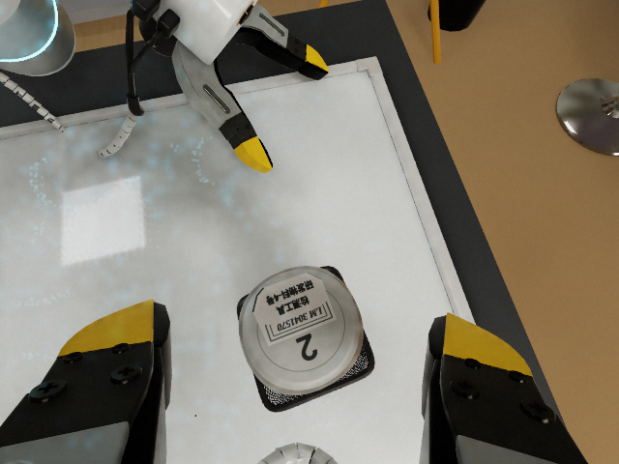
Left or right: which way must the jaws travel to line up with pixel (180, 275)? left
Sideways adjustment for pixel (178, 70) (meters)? 0.12m left
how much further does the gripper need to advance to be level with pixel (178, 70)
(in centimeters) 20cm
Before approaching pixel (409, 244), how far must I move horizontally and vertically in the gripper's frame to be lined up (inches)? 5in right / 1in down
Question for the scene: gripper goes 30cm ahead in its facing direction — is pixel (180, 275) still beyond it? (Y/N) N
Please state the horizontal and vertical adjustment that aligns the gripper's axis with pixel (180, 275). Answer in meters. 0.14m left / 0.06m down
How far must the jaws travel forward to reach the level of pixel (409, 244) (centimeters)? 21cm
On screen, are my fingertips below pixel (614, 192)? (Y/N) Y
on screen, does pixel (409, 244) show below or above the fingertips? above
